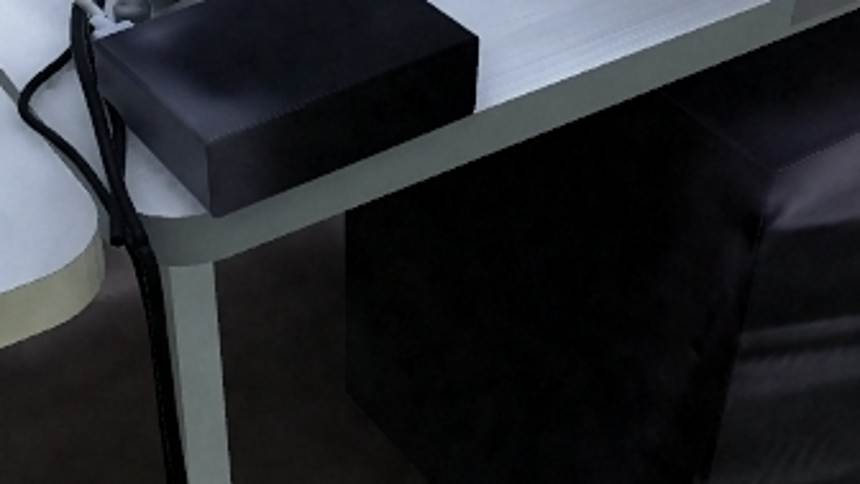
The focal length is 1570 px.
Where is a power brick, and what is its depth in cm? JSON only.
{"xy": [246, 93], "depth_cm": 59.1}
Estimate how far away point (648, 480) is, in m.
1.124
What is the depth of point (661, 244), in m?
1.005
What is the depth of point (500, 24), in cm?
70.4
